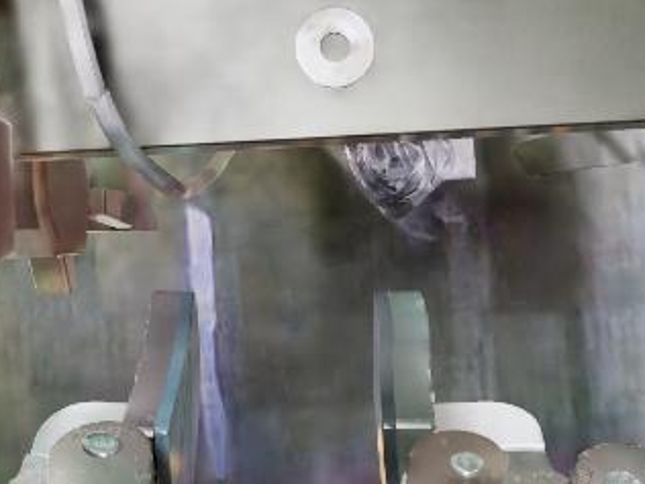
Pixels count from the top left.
Does the metal washer at x=350, y=29 measure less than 4 cm from side to side? Reply YES or NO.
YES
I'd like the distance from the camera to the metal washer at x=350, y=29. Report lengths in cm. Number only.
27.2
